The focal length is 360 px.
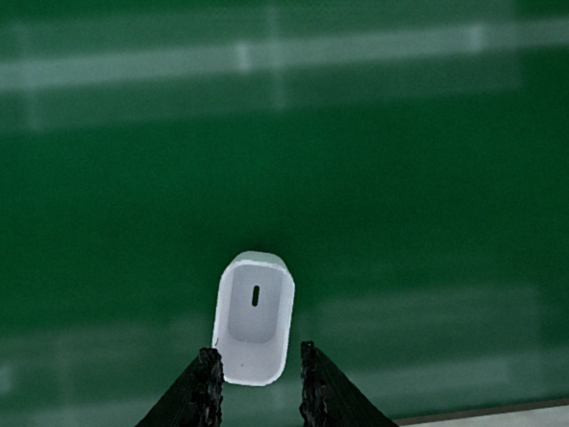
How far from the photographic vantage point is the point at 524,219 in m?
0.179

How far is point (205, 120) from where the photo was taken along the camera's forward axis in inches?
6.76

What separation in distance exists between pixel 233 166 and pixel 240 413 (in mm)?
117

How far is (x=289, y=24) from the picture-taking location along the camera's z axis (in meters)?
0.175

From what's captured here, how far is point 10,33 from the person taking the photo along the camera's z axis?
0.168 m

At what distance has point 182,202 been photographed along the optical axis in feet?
0.557

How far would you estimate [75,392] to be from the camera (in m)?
0.164

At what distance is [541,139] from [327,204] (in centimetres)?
10.9

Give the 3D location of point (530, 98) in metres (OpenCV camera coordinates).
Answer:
(0.118, -0.055, 0.181)

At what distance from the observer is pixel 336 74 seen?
176 millimetres

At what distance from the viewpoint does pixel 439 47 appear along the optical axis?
7.06 inches

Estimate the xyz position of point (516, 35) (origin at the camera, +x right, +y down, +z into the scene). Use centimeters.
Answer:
(11.1, -8.5, 18.2)

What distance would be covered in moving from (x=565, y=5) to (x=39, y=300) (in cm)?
28.5

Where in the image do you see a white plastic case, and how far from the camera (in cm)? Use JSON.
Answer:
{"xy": [260, 364], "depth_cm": 14.3}

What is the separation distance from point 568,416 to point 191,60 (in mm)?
246
